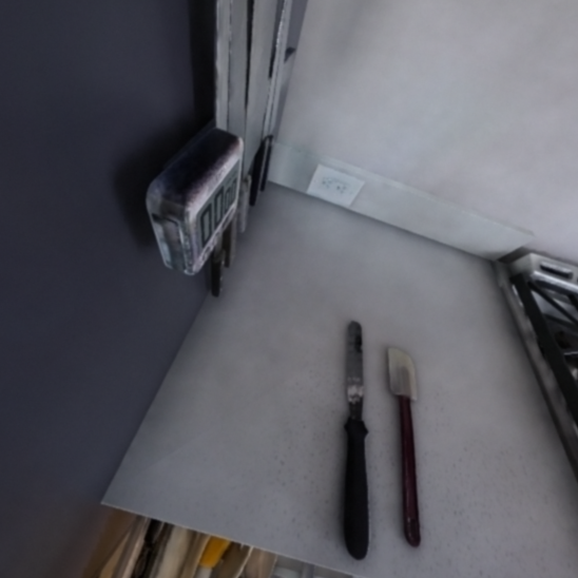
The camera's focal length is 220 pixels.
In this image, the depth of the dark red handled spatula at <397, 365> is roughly 40.9 cm.
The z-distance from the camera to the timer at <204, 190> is 10.1 cm.
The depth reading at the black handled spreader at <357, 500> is 30.0 cm.
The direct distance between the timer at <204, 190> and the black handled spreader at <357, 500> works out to 37.8 cm.
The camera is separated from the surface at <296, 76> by 38.2 cm.
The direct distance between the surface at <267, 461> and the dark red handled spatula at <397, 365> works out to 25.3 cm.
